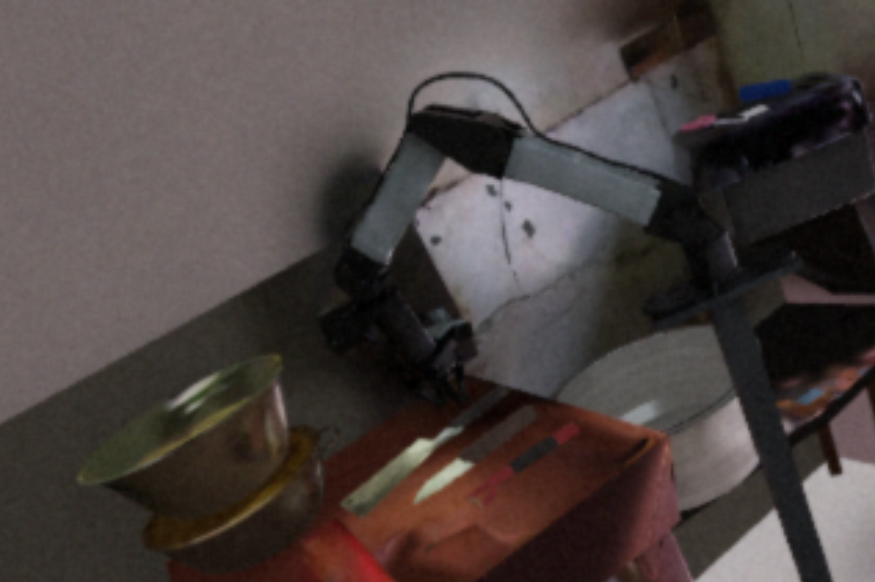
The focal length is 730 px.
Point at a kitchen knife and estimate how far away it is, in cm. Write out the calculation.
Pixel: (456, 467)
Edges: (417, 495), (535, 408)
Size in the image = sqrt((535 - 417)^2 + (495 - 408)^2) = 147 px
True size ≈ 21.2 cm
Distance = focal length * true size / size in the image = 730 * 21.2 / 147 = 105.3 cm
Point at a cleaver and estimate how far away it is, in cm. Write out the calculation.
Pixel: (376, 484)
Edges: (350, 511), (502, 386)
Size in the image = sqrt((502 - 350)^2 + (511 - 386)^2) = 197 px
True size ≈ 31.1 cm
Distance = focal length * true size / size in the image = 730 * 31.1 / 197 = 115.2 cm
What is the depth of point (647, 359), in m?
1.563
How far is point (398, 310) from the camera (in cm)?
103.6
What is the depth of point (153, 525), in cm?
108.1
